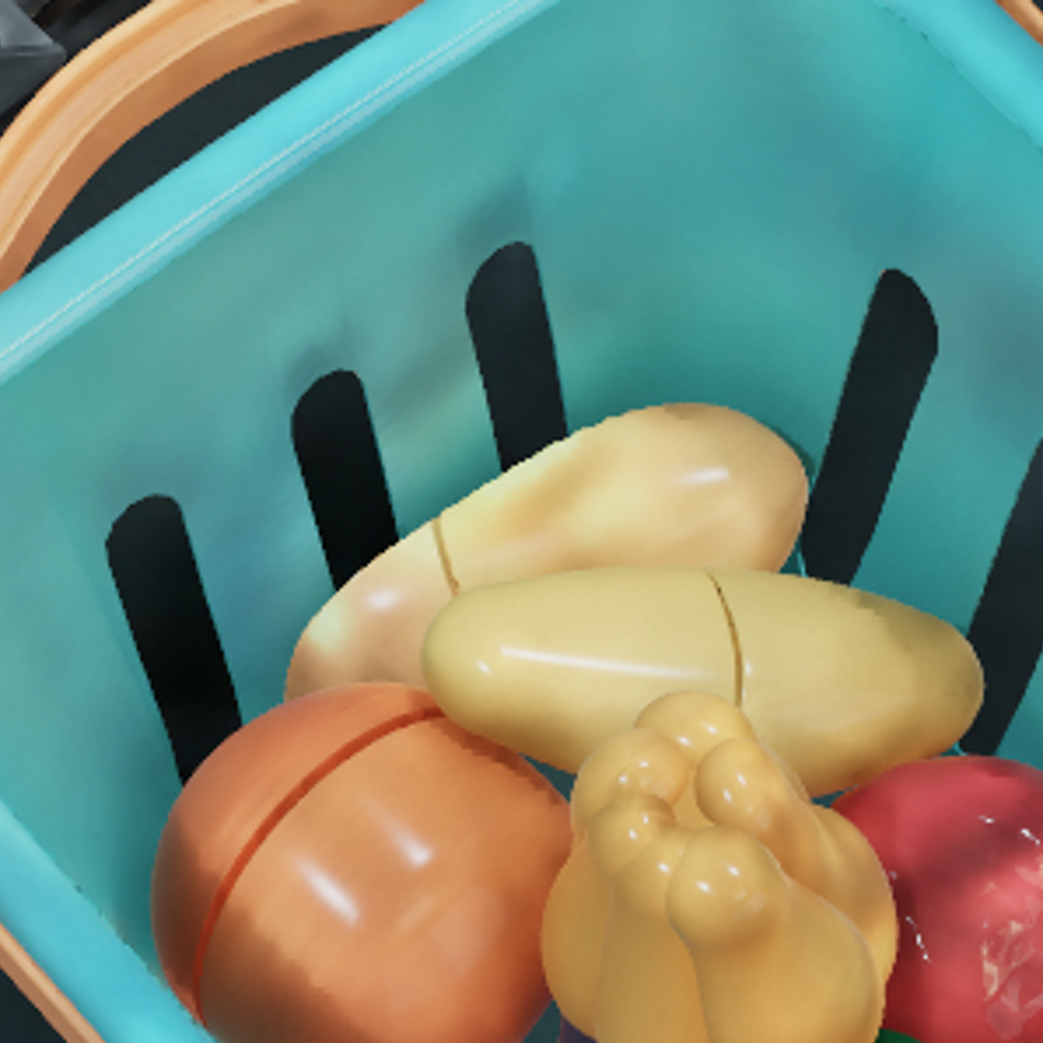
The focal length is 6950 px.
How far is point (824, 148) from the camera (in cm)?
95.7
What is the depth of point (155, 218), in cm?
91.9
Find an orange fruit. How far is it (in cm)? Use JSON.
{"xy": [243, 775], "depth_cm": 96.0}
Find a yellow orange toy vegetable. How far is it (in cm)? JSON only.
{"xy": [743, 883], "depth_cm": 91.2}
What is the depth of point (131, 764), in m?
0.988
